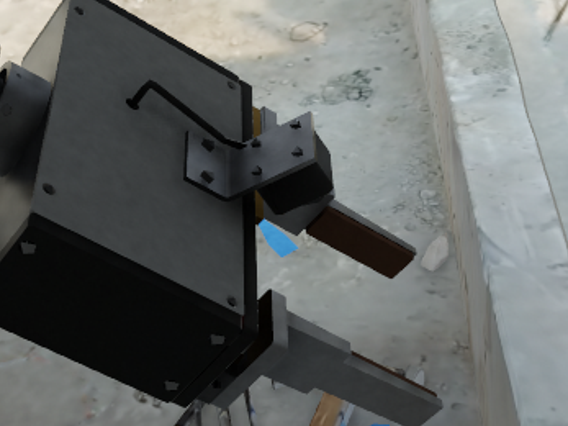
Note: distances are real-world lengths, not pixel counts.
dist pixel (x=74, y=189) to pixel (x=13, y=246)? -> 1.2 inches
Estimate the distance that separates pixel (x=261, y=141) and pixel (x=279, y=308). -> 2.5 inches
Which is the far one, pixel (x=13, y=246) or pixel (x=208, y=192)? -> Pixel (x=208, y=192)
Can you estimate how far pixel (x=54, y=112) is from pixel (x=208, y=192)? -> 2.4 inches
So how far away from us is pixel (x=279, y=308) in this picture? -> 15.9 inches
